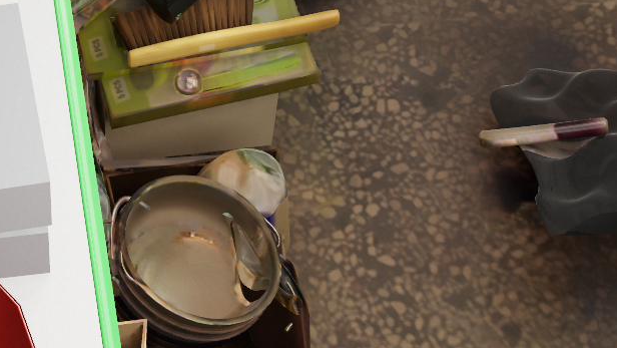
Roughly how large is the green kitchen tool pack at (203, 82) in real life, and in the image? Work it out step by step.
Real size ~ 32.2 cm
Endpoints: (105, 104), (313, 59)
Size in the image = sqrt((313 - 105)**2 + (104 - 59)**2) = 213 px
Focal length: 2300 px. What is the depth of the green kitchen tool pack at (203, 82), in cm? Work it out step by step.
Depth = focal length * real size / size in the image = 2300 * 32.2 / 213 = 347.7 cm
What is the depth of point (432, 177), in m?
3.63
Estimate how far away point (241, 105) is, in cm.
351.3
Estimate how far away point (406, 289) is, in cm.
353.8
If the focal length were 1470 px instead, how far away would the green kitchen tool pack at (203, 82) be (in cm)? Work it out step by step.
Depth = focal length * real size / size in the image = 1470 * 32.2 / 213 = 222.2 cm
